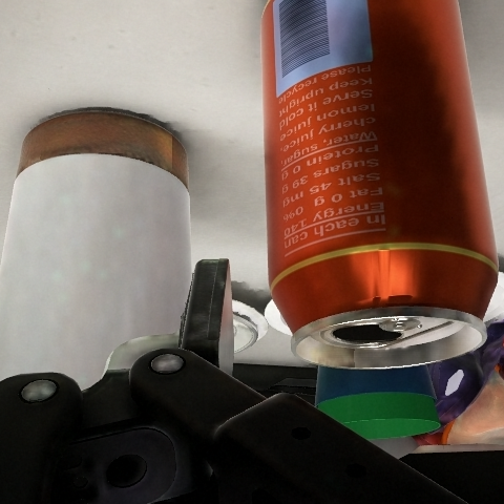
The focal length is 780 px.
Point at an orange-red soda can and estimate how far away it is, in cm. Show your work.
Position in the image: (376, 160)
Opposite edges: (265, 186), (486, 179)
Apparent span = sqrt((486 - 265)^2 + (186 - 179)^2) = 221 px
Physical span: about 6.2 cm
Distance from the camera = focal length * physical span / apparent span = 780 * 6.2 / 221 = 21.9 cm
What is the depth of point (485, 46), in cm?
29.2
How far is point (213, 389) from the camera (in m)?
0.11
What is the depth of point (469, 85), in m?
0.23
